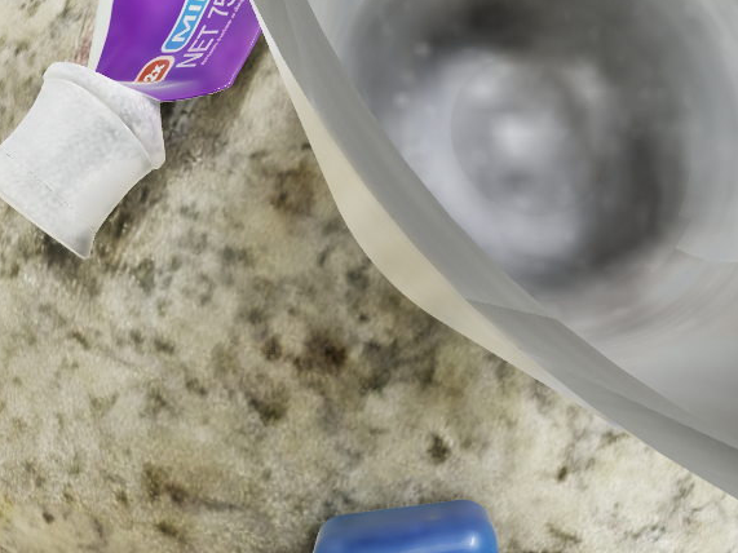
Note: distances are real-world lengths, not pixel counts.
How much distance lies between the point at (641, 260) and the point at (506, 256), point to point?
0.029 metres.
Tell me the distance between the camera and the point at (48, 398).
0.113 metres.
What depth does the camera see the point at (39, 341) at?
0.112 metres.
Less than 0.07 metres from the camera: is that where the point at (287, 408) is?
No.
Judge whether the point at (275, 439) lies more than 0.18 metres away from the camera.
No.
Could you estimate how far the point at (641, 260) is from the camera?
0.095 metres.
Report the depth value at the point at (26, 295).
0.112 metres.
